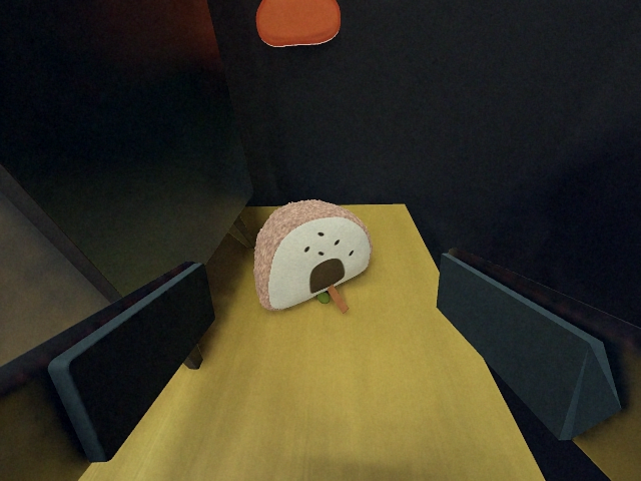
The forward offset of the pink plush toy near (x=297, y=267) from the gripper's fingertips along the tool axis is 0.25 m.
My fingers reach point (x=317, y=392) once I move 0.00 m to the left, 0.22 m down and 0.15 m forward.
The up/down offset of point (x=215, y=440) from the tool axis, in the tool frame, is 0.24 m down.
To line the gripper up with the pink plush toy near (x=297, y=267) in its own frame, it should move 0.03 m to the left and 0.09 m down.
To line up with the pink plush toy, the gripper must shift left.
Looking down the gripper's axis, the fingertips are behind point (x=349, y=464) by 0.09 m.
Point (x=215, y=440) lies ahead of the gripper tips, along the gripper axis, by 0.11 m.
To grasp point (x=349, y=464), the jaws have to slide right.
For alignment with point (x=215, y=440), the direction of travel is left.
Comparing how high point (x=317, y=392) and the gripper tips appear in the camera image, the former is lower.
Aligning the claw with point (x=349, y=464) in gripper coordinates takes 0.03 m to the right and 0.24 m down.
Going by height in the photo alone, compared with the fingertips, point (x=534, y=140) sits higher.
